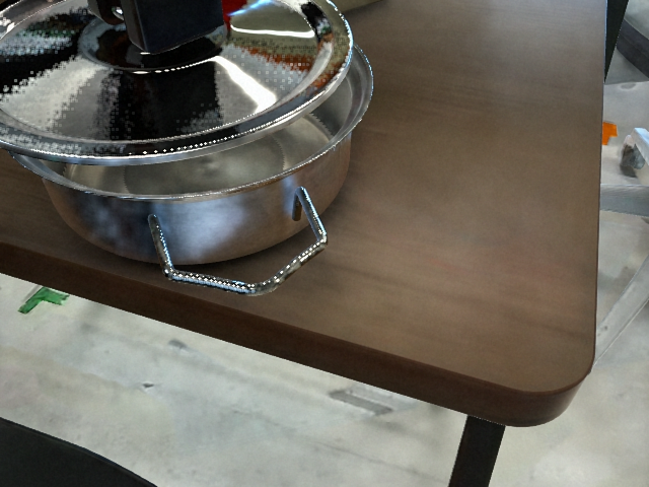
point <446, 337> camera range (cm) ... 13.7
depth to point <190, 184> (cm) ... 17.4
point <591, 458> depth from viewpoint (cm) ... 84.5
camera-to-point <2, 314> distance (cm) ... 101.6
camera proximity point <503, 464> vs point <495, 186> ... point <495, 186>
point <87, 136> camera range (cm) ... 12.1
